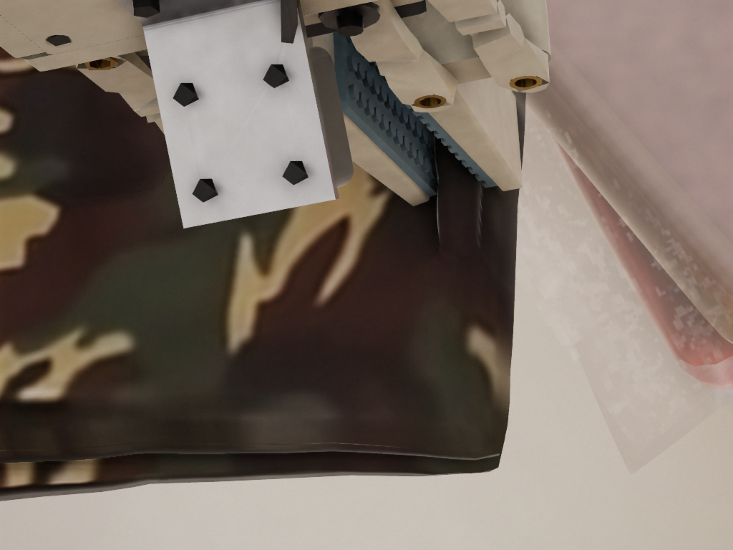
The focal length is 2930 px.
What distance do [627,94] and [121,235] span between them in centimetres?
21.1

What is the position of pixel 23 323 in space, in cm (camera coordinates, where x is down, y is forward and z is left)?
(1.0, 61.3, 7.2)

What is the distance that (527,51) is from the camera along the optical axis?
1.713ft

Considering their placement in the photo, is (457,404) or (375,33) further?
(457,404)

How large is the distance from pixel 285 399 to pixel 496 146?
0.224 ft

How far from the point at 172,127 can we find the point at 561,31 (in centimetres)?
33.3

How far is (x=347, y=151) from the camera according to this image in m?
0.492

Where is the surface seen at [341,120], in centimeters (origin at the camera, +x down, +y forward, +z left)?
(-2.6, 49.1, 0.4)

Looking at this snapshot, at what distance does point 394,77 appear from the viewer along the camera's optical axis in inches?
20.71

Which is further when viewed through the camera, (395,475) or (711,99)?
(711,99)

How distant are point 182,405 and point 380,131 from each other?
7.3 cm

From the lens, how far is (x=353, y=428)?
593 mm

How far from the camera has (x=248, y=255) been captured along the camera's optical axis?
61.2cm

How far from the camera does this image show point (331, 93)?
1.604 feet

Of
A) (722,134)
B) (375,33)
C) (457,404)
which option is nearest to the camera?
(375,33)

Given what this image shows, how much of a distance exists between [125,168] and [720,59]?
0.216 m

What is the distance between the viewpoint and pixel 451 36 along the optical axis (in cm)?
53.4

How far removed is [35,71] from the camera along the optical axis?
0.649m

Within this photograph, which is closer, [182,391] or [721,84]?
[182,391]

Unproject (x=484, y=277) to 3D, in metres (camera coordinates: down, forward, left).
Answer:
(0.001, 0.593, -0.024)

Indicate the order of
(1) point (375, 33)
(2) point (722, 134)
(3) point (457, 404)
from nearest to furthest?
(1) point (375, 33) < (3) point (457, 404) < (2) point (722, 134)

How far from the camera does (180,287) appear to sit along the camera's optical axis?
609mm
